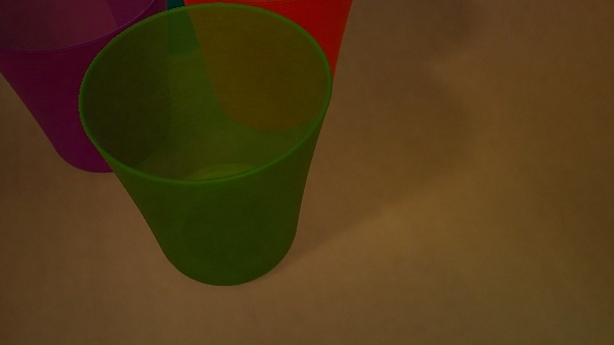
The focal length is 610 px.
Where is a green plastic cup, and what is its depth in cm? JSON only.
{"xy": [212, 143], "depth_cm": 24.4}
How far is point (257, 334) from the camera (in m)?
0.210
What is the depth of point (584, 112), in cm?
26.4
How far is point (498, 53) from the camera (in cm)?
29.2
